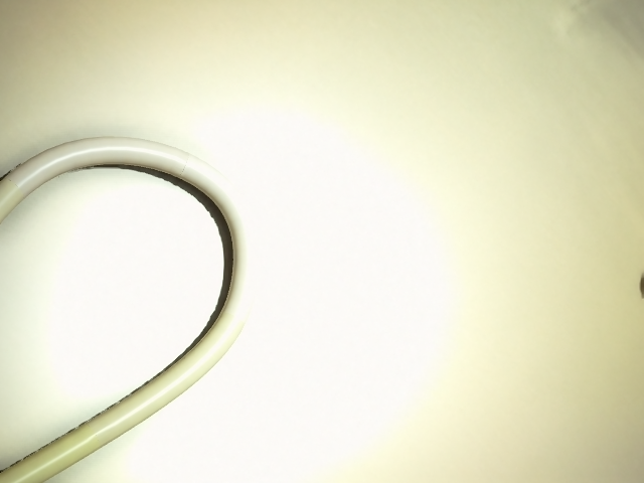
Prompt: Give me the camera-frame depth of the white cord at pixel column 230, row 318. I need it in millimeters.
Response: 334mm

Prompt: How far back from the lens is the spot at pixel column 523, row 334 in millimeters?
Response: 373mm

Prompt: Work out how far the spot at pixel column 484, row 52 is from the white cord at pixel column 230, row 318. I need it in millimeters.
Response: 102mm

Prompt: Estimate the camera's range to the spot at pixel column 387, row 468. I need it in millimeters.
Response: 351mm

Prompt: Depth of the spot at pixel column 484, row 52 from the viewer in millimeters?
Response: 382mm

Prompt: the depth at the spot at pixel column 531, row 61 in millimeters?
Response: 388mm

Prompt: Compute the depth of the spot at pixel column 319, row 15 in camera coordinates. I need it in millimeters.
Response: 364mm

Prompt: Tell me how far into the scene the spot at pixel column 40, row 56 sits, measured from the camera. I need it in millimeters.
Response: 332mm

